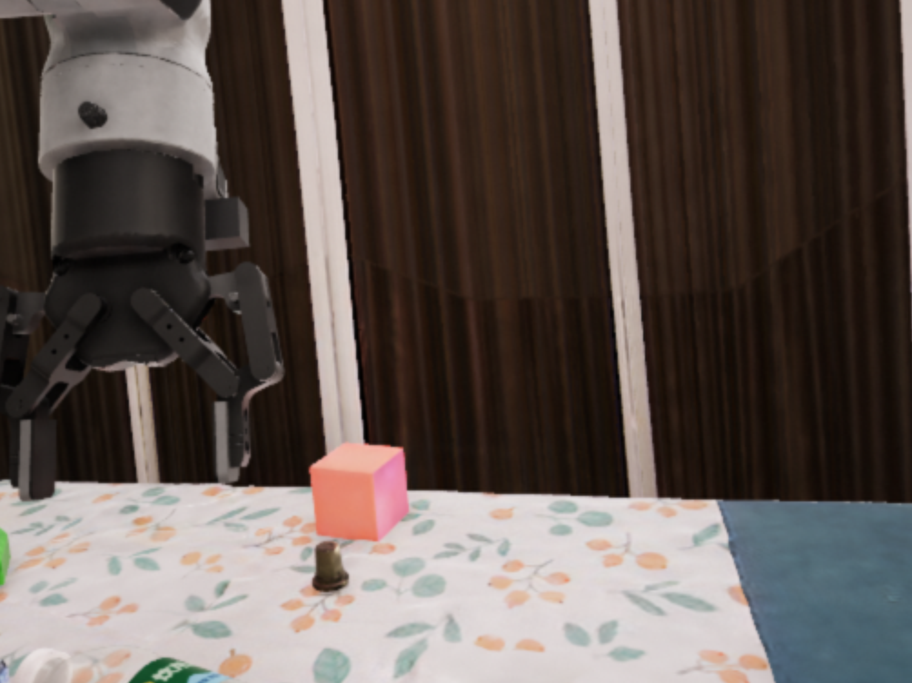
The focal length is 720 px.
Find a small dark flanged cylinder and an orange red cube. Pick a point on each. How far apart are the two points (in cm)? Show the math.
Small dark flanged cylinder: at (333, 578), depth ≈ 61.1 cm
Orange red cube: at (344, 507), depth ≈ 70.0 cm
Offset across the image ≈ 2.9 cm
Depth offset = 70.0 - 61.1 = 8.9 cm
Distance = √(offset across the image² + depth offset²) = √(2.9² + 8.9²) = 9.4 cm
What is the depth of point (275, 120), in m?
1.029
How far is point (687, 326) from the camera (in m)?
1.086
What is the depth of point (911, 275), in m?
0.758
